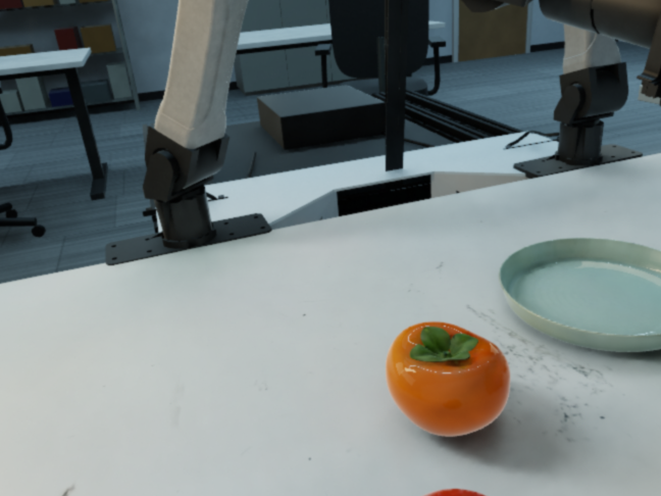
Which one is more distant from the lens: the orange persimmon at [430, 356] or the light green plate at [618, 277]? the light green plate
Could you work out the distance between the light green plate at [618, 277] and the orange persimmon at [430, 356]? about 10.9 inches
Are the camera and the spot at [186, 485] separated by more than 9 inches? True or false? true
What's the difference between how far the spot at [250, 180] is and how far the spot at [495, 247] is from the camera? about 12.2 inches
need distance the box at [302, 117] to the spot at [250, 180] about 11.8 inches
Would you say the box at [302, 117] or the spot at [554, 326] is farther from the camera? the box at [302, 117]
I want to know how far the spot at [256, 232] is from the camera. about 29.2 inches
